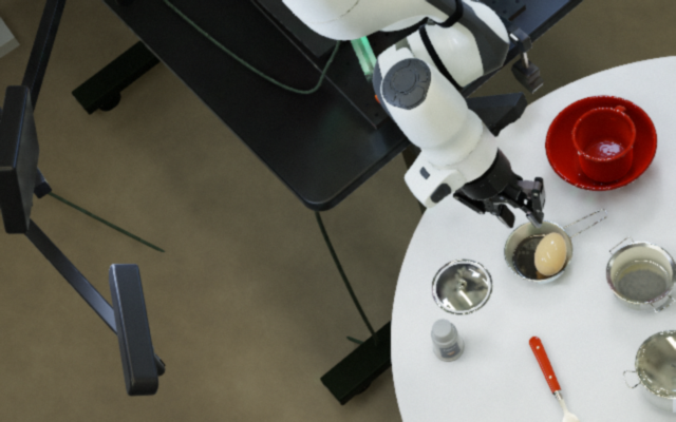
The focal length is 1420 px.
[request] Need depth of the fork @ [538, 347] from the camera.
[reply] 7 feet
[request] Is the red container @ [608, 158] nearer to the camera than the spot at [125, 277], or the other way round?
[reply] the spot at [125, 277]
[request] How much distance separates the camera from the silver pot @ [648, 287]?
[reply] 7 feet
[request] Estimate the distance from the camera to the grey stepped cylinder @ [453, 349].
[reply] 7 feet
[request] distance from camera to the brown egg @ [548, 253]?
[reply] 7 feet
